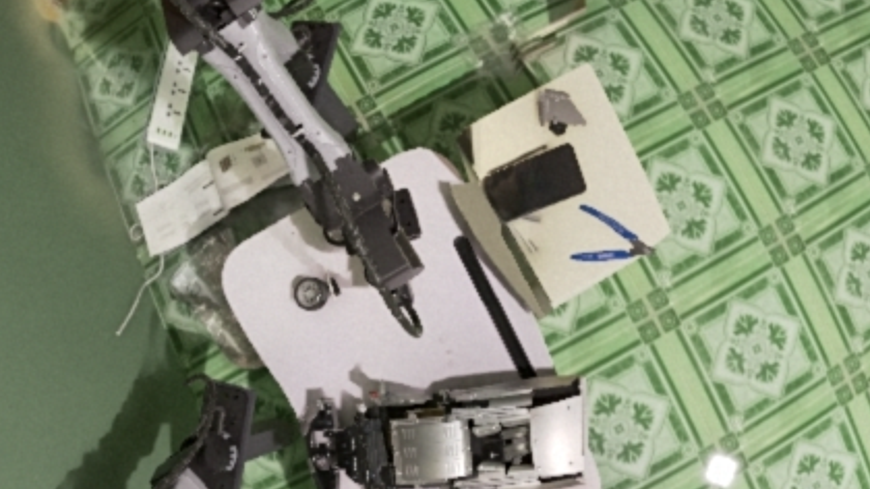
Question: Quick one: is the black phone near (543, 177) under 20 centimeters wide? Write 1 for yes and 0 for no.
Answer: 1

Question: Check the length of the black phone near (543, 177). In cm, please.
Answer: Approx. 14.5 centimeters.

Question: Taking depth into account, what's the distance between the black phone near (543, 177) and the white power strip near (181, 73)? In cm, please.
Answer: Approx. 85.8 centimeters.

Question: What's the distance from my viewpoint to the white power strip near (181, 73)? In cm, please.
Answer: Approx. 123.0 centimeters.

